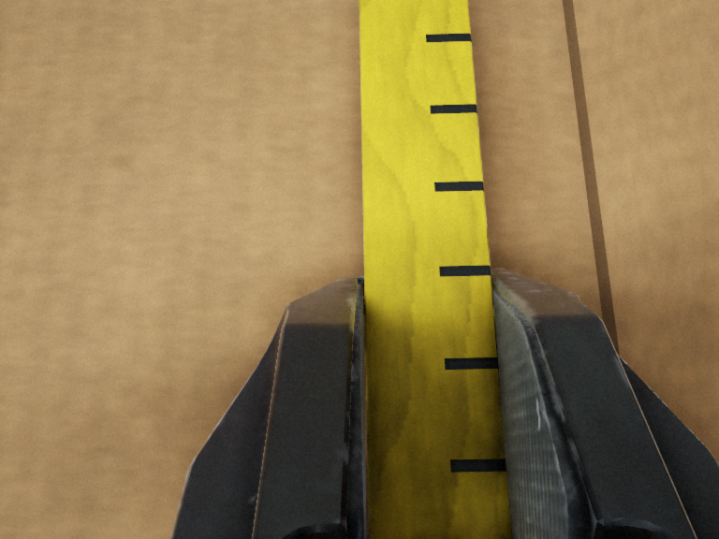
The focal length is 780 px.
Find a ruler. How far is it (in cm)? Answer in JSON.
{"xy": [414, 298], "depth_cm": 9.7}
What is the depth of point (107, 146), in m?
0.132
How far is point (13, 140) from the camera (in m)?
0.132
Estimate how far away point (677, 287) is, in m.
0.115
